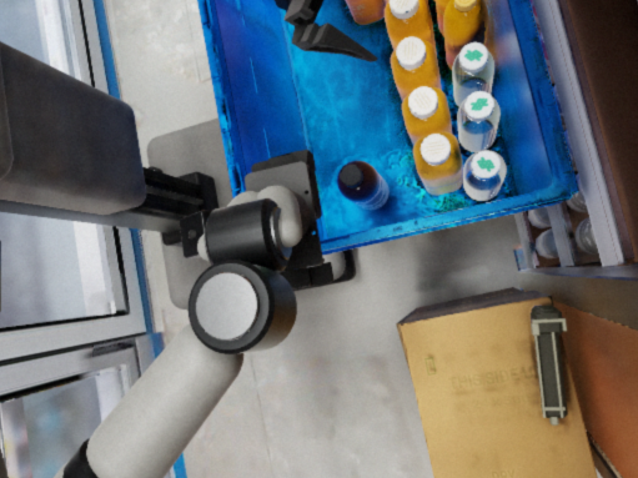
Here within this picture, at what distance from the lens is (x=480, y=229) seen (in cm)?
135.3

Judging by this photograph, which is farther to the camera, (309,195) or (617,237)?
(617,237)

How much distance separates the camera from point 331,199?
1.003 m

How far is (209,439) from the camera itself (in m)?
1.515

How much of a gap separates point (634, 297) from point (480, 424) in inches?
15.63

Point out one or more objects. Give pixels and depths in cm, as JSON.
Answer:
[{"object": "brown cardboard box", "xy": [498, 468], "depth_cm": 73.2}, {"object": "prune juice bottle", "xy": [372, 185], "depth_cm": 82.4}]

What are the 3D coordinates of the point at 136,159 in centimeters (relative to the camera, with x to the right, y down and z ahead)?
(-27.8, -12.2, 80.4)

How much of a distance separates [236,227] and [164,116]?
133.8 cm

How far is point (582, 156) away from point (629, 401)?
0.264m

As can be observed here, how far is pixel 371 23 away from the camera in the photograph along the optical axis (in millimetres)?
997

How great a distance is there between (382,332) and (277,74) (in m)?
0.751

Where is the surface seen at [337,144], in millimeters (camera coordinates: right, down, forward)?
(35, -179, 1005)

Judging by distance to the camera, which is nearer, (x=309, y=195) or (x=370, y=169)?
(x=309, y=195)

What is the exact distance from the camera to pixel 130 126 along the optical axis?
2.646 ft

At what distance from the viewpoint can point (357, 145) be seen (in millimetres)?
995

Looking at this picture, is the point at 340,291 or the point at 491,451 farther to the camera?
the point at 340,291

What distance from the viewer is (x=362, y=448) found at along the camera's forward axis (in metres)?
1.400

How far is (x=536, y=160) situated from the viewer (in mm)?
688
